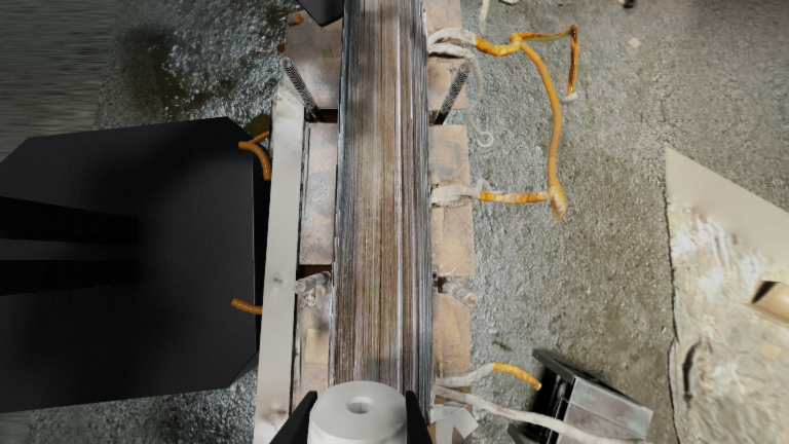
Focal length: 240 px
The light grey bar at <283, 188>: how do the jaws need to move on all three axes to get there, in centimetres? Round it. -> 12 centimetres left / 4 centimetres up / 21 centimetres forward
I need to center on the threaded rod at <456, 291>. Shift left or right? -> right
In the approach direction, what's the distance between the fingertips and the threaded rod at <456, 291>, in centimetres? Round it. -> about 11 centimetres
